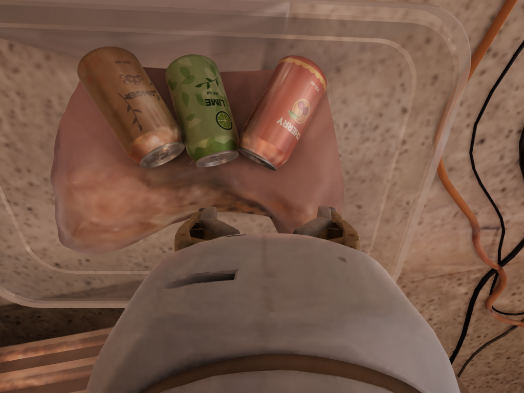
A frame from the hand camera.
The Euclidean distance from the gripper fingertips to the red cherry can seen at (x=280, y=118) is 11 cm.
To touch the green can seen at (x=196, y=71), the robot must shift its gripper 8 cm left, 14 cm up and 8 cm forward.
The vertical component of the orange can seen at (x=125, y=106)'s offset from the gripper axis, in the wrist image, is 10 cm up.
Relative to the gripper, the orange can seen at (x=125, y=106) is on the left.
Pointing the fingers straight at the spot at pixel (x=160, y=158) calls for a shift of 13 cm left and 5 cm up.
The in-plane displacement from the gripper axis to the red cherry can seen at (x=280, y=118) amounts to 2 cm right and 9 cm up.
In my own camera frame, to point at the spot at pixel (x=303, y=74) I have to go up.
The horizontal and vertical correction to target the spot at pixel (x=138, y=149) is 13 cm left and 6 cm up.
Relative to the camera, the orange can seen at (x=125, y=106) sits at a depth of 23 cm.
